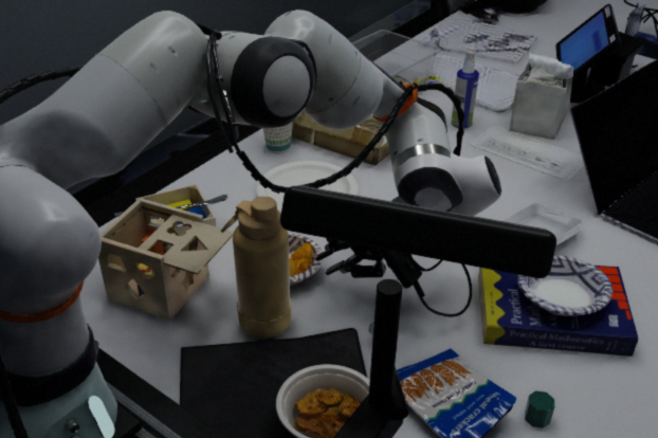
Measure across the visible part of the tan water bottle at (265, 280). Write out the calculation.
True size ≈ 9.0 cm
Opposite edges: (236, 282), (289, 280)
Size in the image = √((289 - 236)² + (282 - 280)²) = 53 px
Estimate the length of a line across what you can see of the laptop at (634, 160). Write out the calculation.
True size ≈ 34.2 cm
Opposite edges: (615, 83), (654, 239)
Size in the image = √((654 - 615)² + (239 - 83)²) = 161 px
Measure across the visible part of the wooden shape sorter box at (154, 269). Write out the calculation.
True size ≈ 19.4 cm
Opposite edges: (141, 309), (175, 208)
Size in the image = √((175 - 141)² + (309 - 208)²) = 107 px
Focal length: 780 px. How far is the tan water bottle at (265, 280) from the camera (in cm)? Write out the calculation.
Distance from the camera = focal length · true size / size in the image = 780 · 9.0 / 53 = 132.5 cm
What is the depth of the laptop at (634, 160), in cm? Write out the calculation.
Distance from the camera = focal length · true size / size in the image = 780 · 34.2 / 161 = 165.7 cm
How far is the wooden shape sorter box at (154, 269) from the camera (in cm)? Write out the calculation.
Distance from the camera = focal length · true size / size in the image = 780 · 19.4 / 107 = 141.4 cm
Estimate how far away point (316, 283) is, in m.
1.46
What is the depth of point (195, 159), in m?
3.25
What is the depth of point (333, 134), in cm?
178.3
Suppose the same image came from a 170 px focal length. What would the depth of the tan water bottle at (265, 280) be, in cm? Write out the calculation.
Distance from the camera = focal length · true size / size in the image = 170 · 9.0 / 53 = 28.9 cm
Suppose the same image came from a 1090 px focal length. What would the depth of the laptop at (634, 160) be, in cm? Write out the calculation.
Distance from the camera = focal length · true size / size in the image = 1090 · 34.2 / 161 = 231.5 cm
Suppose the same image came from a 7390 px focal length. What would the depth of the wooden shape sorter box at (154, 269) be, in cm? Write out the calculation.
Distance from the camera = focal length · true size / size in the image = 7390 · 19.4 / 107 = 1339.9 cm
